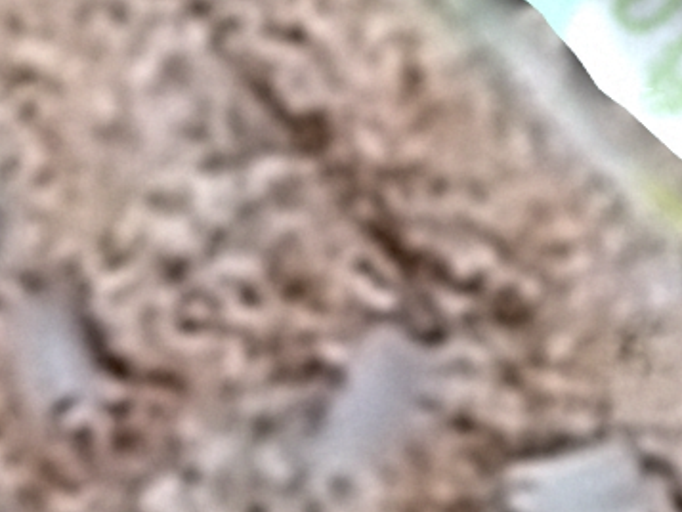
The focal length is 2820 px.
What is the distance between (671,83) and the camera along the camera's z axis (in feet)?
2.526

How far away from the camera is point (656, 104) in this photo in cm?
77.3

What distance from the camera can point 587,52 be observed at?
776 mm

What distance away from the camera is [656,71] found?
30.30 inches

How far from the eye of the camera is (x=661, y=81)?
2.527ft

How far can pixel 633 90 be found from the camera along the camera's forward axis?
2.536 ft

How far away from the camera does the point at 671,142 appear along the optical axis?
77.4cm

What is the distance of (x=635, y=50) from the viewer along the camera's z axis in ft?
2.523

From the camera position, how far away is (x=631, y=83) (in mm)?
772
